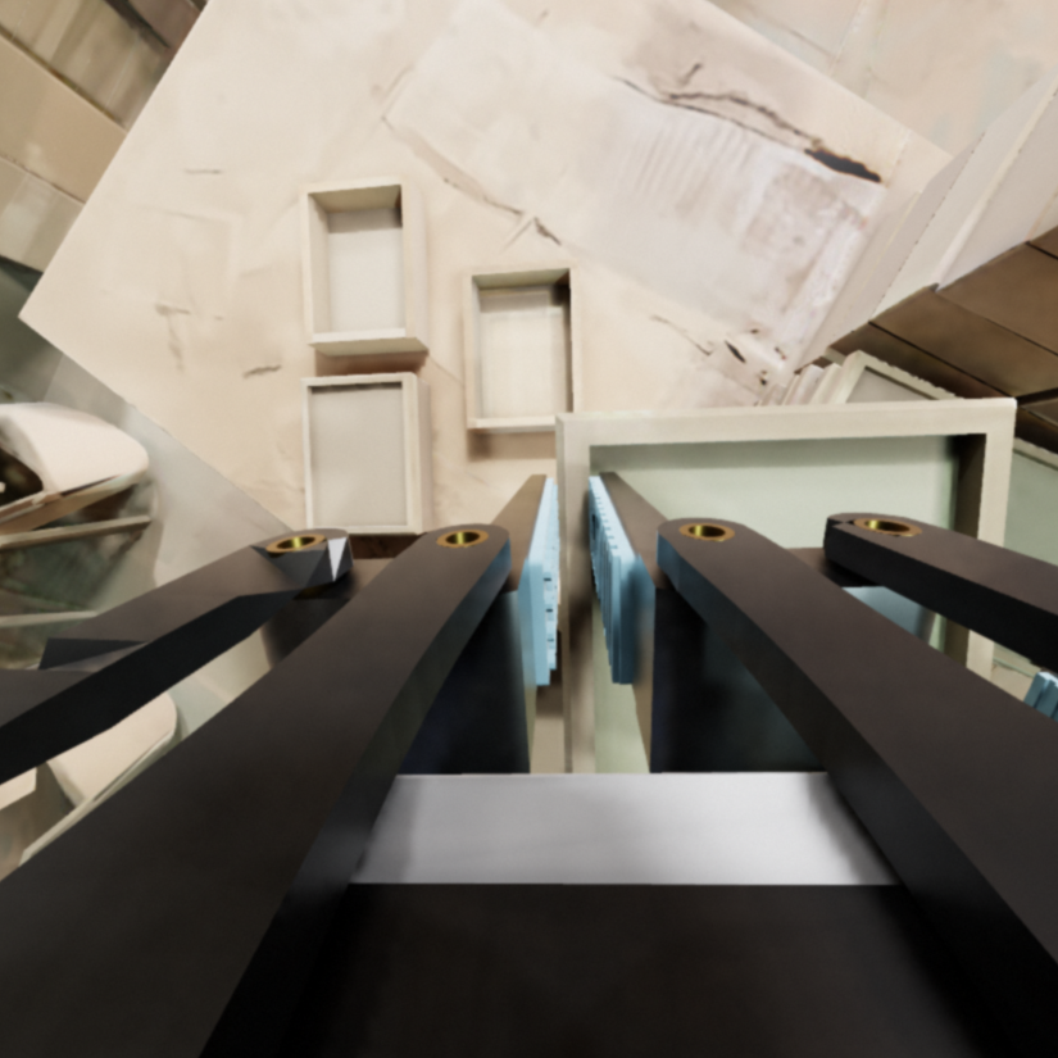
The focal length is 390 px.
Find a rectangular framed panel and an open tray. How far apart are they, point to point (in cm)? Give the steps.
Rectangular framed panel: at (345, 423), depth ≈ 43.6 cm
Open tray: at (382, 257), depth ≈ 46.8 cm
Gap across the image ≈ 20.8 cm
Depth gap = 46.8 - 43.6 = 3.2 cm
Total distance = √(gap across the image² + depth gap²) = √(20.8² + 3.2²) = 21.0 cm
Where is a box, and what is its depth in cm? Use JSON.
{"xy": [1003, 267], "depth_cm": 22.9}
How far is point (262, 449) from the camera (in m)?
0.496
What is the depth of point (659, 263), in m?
0.448
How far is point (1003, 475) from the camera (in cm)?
11.1
